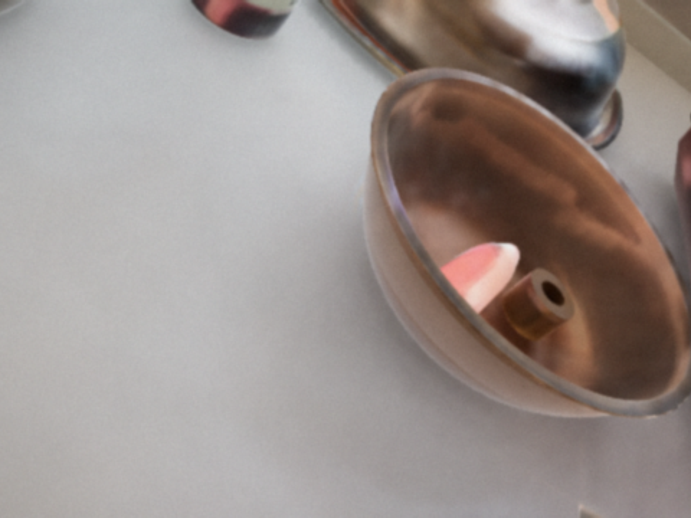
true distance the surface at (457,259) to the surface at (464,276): 19 mm.
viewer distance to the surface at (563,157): 470 mm.
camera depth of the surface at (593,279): 464 mm.
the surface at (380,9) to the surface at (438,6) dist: 37 mm.
